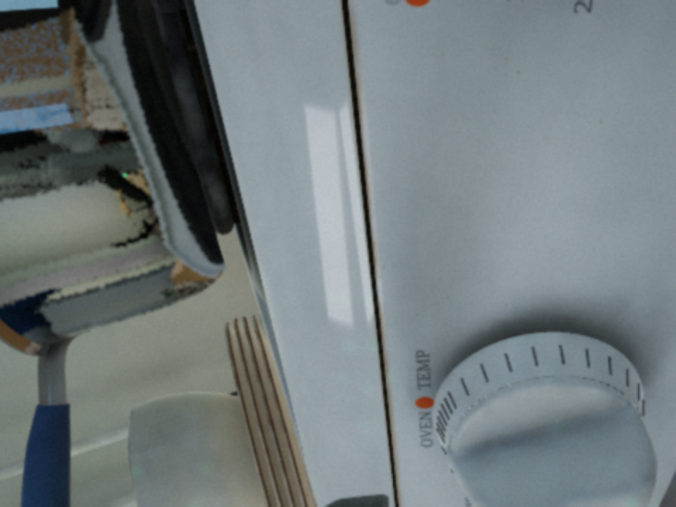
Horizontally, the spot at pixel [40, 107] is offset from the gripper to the left.
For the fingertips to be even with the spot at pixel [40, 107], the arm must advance 15 mm.
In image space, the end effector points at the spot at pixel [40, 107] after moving up.
